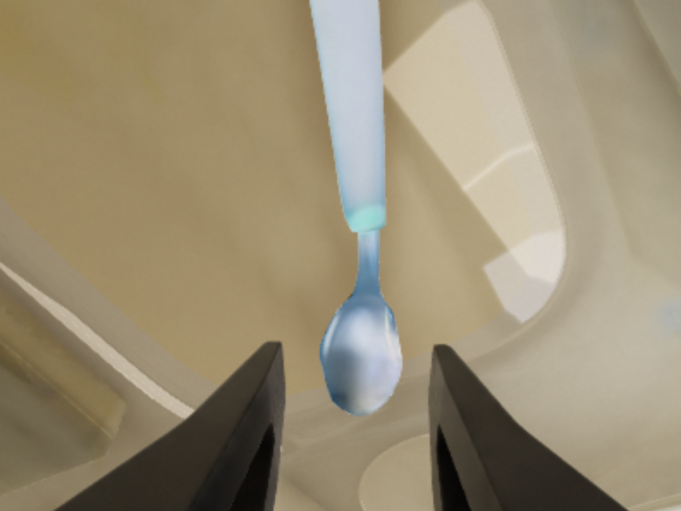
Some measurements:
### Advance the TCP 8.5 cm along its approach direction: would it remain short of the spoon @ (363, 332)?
no

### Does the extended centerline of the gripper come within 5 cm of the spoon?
yes

